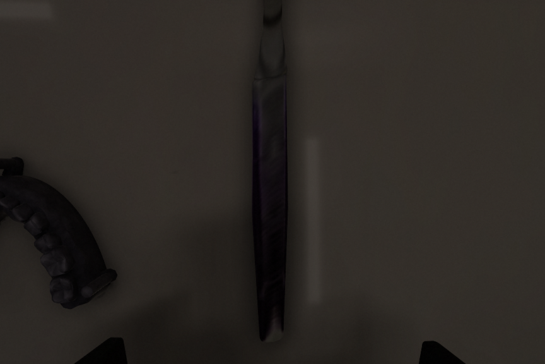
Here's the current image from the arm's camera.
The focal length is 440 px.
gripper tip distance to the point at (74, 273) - 10.7 centimeters
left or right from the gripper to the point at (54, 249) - Left
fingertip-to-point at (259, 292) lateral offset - 0.6 centimeters to the left
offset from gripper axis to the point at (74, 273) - 8.0 centimeters to the left and 2.5 centimeters down
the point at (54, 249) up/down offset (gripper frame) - 1.2 centimeters down
